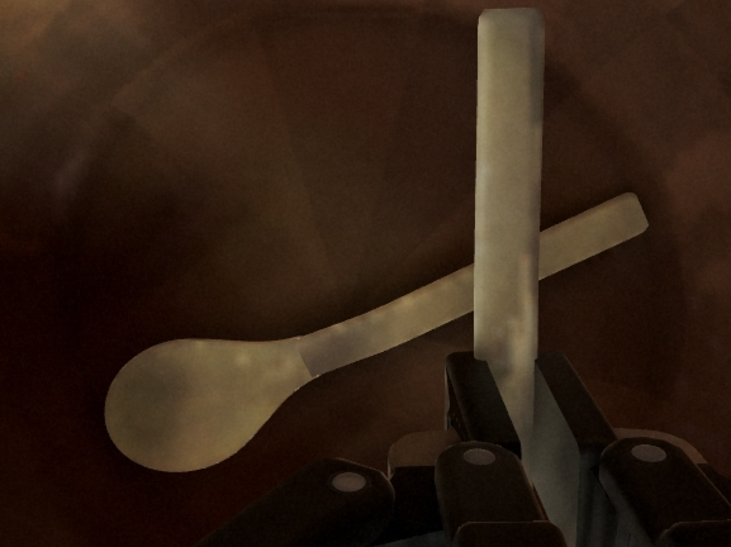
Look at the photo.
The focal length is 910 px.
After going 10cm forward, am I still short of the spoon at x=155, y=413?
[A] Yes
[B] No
B
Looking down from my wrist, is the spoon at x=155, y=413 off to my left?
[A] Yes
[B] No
A
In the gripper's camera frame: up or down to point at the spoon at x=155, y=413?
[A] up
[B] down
B
